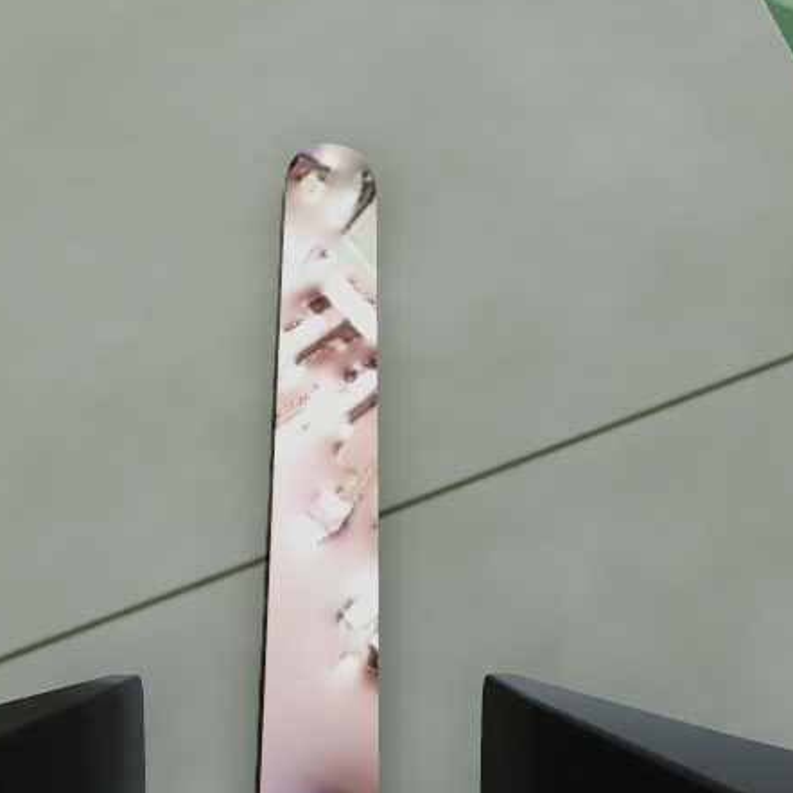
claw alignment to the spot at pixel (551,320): Right by 3.2 cm / up by 3.3 cm.
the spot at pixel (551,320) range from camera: 11.7 cm.
